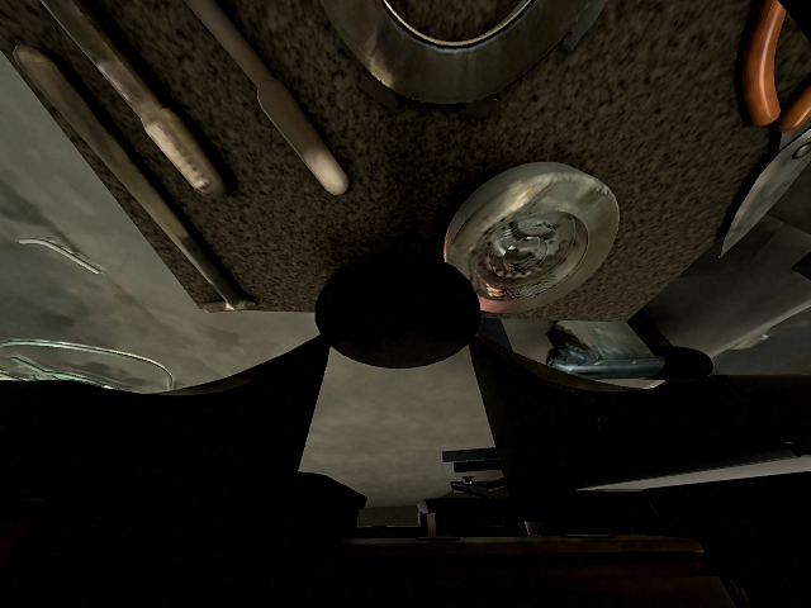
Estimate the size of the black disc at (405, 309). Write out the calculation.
True size ≈ 8.5 cm
Opposite edges: (314, 309), (480, 309)
Size in the image = 480 - 314 = 166 px
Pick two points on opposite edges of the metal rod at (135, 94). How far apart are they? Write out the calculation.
True size ≈ 1.3 cm
Opposite edges: (126, 102), (151, 82)
Size in the image = √((151 - 126)² + (102 - 82)²) = 32 px
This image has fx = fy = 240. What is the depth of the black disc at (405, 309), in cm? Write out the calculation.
Depth = focal length · true size / size in the image = 240 · 8.5 / 166 = 12.3 cm
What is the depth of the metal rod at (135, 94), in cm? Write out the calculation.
Depth = focal length · true size / size in the image = 240 · 1.3 / 32 = 9.8 cm
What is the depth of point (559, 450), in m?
0.071
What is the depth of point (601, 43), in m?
0.104
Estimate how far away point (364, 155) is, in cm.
13.1
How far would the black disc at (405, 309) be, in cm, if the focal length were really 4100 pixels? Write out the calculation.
Depth = focal length · true size / size in the image = 4100 · 8.5 / 166 = 209.9 cm
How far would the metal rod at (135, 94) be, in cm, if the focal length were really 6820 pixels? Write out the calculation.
Depth = focal length · true size / size in the image = 6820 · 1.3 / 32 = 277.1 cm
